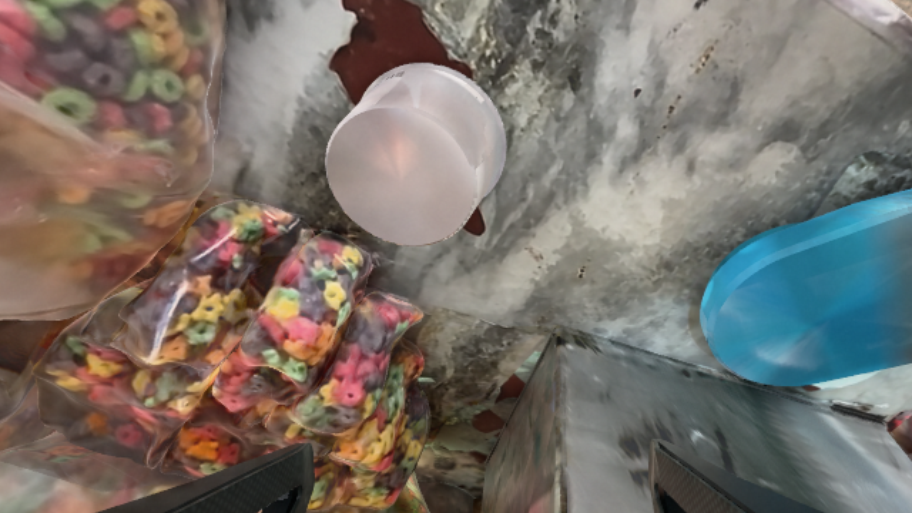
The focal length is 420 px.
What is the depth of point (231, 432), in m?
0.333
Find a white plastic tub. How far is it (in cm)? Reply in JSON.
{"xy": [406, 166], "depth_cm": 24.0}
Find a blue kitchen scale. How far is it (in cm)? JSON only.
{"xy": [867, 277], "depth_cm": 29.2}
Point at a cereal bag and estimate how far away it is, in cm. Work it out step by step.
Pixel: (242, 281)
Edge pixels: (171, 253), (252, 320)
Apparent size = sqrt((252 - 171)^2 + (320 - 253)^2) = 105 px
Real size: about 7.4 cm
Depth = focal length * real size / apparent size = 420 * 7.4 / 105 = 29.6 cm
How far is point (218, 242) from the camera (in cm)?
30.3
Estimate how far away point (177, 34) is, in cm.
22.4
